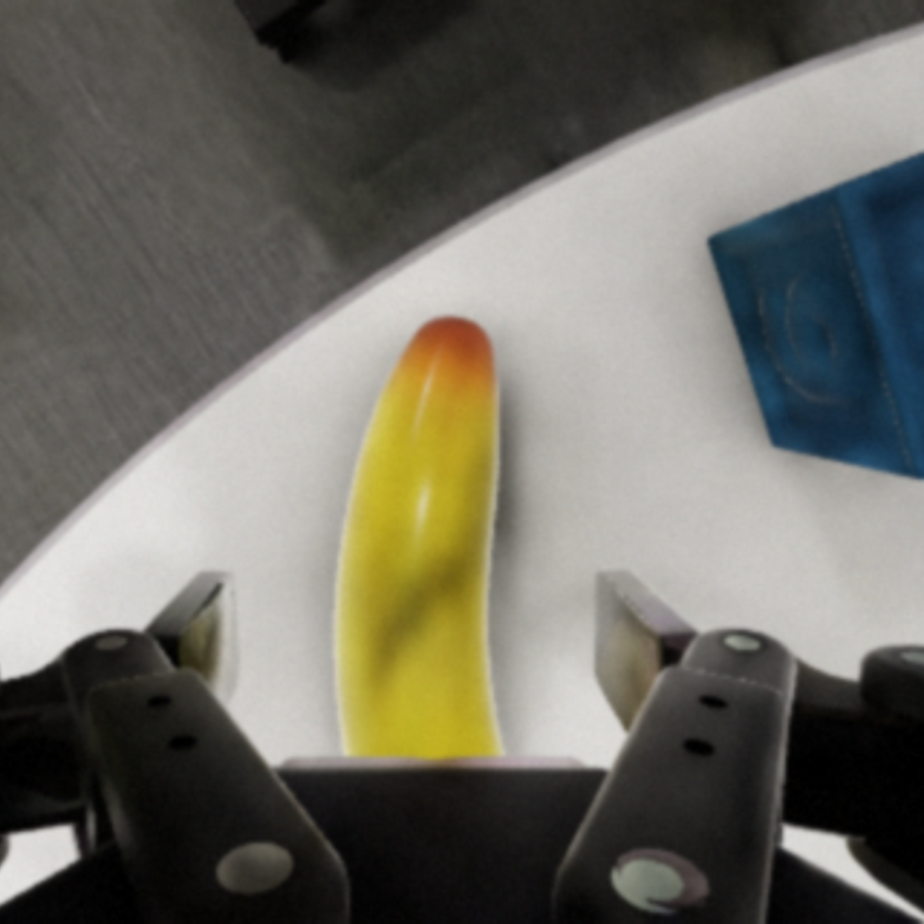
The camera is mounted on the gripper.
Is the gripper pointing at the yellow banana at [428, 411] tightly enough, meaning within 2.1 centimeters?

no

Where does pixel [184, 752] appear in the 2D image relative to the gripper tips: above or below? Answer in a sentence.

Pixel [184, 752] appears below the gripper tips in the 2D image.

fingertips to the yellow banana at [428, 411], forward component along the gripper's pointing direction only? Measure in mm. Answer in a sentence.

Ignoring sideways offset, the yellow banana at [428, 411] is ahead of the fingertips along the gripper's axis by 12 millimeters.

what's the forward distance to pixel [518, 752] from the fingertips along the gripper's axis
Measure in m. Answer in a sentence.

The approach depth from the fingertips to pixel [518, 752] is about 0.040 meters.

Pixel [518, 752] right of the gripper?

yes

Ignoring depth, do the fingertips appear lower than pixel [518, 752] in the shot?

No.

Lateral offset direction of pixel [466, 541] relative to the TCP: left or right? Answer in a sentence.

In the photo, pixel [466, 541] is found to the right of the gripper.

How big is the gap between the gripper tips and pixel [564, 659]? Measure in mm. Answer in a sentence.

Measured at the fingertips, my distance to pixel [564, 659] is 63 millimeters.

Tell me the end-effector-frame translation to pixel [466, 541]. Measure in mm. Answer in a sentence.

Measured from the fingertips in the gripper frame, pixel [466, 541] lies 12 millimeters right, 12 millimeters up and 9 millimeters forward.

